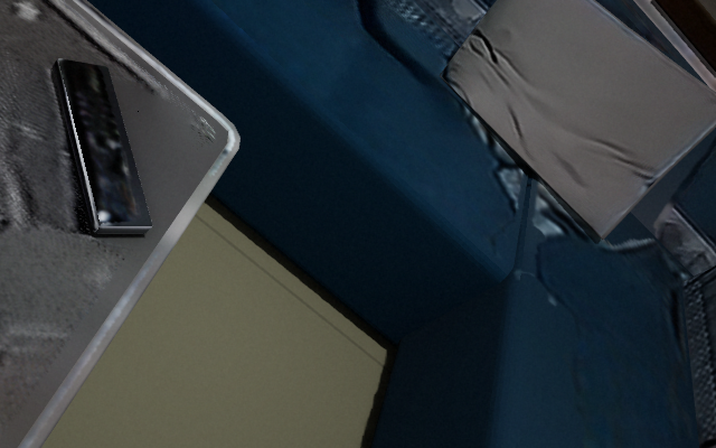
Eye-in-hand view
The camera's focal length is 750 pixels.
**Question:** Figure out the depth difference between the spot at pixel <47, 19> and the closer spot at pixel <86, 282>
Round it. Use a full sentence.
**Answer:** Measured from the camera, the spot at pixel <47, 19> sits behind the spot at pixel <86, 282> by 10 cm.

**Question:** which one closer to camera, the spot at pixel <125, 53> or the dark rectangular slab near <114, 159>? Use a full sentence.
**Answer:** Of the spot at pixel <125, 53> and the dark rectangular slab near <114, 159>, the shallower in depth is the dark rectangular slab near <114, 159>.

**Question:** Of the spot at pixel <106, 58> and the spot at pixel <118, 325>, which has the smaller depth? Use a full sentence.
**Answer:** Of the two, the spot at pixel <106, 58> and the spot at pixel <118, 325>, the one nearest the camera is the spot at pixel <118, 325>.

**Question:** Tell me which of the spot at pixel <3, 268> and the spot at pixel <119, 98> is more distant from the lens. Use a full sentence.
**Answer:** Between the spot at pixel <3, 268> and the spot at pixel <119, 98>, the one lying at greater depth is the spot at pixel <119, 98>.

